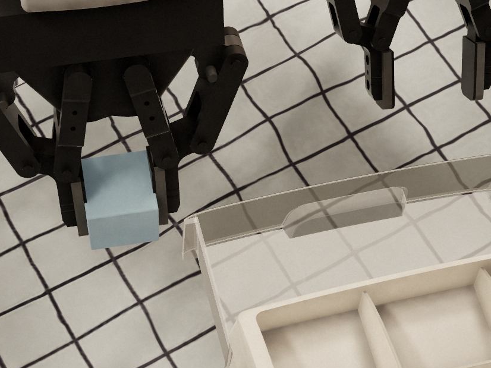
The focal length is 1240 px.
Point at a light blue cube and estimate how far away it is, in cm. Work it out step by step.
Pixel: (122, 223)
Edges: (113, 154), (126, 244)
Span in the image = √((126 − 113)² + (244 − 154)²) = 91 px
Real span ≈ 4.8 cm
Depth = focal length × real span / span in the image = 1240 × 4.8 / 91 = 65.4 cm
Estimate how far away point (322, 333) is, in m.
0.598
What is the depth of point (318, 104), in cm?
88.2
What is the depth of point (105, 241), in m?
0.633
